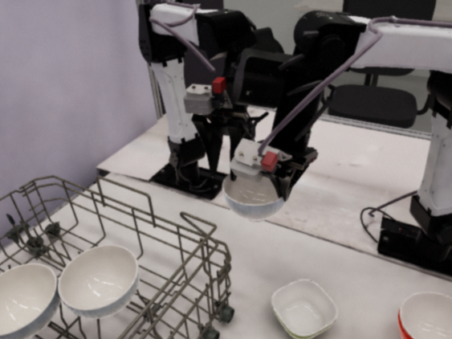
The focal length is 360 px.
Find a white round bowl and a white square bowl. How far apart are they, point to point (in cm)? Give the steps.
White round bowl: pixel (34, 306), depth ~ 57.7 cm
White square bowl: pixel (308, 310), depth ~ 66.8 cm
Offset across the image ~ 46.2 cm
Depth offset = 66.8 - 57.7 = 9.1 cm
Total distance = sqrt(offset across the image**2 + depth offset**2) = sqrt(46.2**2 + 9.1**2) = 47.1 cm
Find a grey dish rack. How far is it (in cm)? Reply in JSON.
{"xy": [209, 336], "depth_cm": 60.4}
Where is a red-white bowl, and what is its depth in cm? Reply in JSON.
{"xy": [427, 326], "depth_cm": 61.2}
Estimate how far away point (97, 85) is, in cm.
101.8
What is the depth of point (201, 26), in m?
0.601
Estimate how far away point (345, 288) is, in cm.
71.1
